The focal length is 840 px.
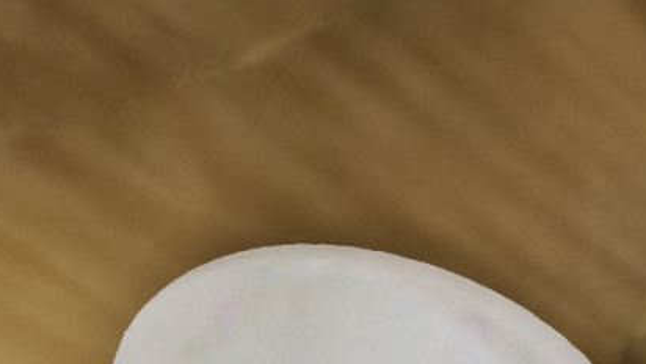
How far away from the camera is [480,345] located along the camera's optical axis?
0.271 feet

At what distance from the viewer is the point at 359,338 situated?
8.2 cm

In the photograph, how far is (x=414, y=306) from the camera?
0.083 m

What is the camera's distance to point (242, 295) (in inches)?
3.42

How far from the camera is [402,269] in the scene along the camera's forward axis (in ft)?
0.276

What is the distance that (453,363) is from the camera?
3.22 inches

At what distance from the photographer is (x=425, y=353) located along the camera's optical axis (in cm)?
8.2

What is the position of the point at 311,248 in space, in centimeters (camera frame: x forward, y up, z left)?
(8.7, -0.7, 0.1)

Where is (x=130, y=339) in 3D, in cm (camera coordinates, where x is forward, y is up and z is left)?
(9.8, -1.9, 2.3)

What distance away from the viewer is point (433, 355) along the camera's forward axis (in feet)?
0.268

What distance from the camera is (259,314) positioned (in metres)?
0.086

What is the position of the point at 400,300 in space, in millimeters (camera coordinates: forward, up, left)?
(83, -12, -8)
